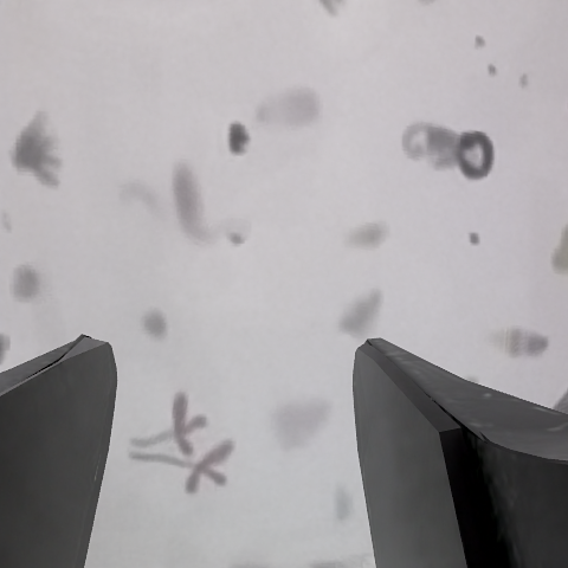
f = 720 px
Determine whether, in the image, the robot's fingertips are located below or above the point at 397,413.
The robot's fingertips appear above the point at 397,413 in the image.
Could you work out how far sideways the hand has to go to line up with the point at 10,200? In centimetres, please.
Should be 7.2cm left.
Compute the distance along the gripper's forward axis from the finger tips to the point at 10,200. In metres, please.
About 0.095m, forward only.
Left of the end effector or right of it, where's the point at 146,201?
Hmm, left.
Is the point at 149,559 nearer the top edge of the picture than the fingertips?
No.
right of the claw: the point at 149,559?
No
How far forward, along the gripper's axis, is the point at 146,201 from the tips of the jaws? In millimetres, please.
107mm forward.
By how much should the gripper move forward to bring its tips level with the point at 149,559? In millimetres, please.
Estimated 27mm.
